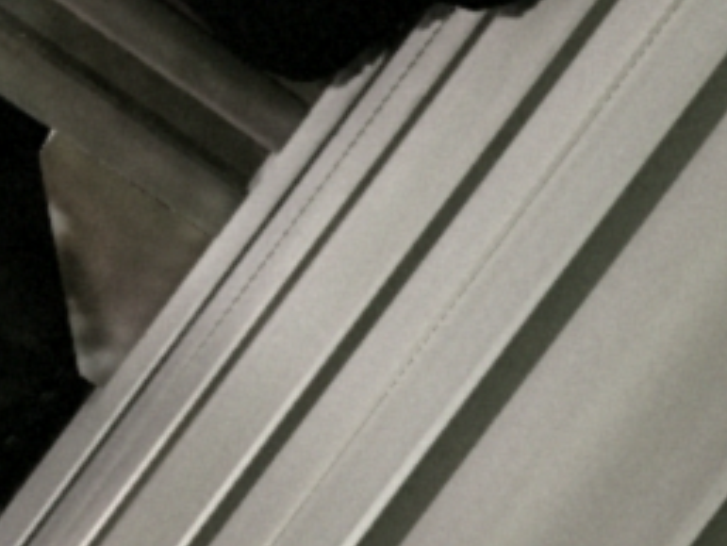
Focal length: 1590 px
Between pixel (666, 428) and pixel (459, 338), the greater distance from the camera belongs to pixel (459, 338).
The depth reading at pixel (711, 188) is 112 millimetres.
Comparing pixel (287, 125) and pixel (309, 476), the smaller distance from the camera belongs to pixel (309, 476).
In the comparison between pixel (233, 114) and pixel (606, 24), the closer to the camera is pixel (606, 24).
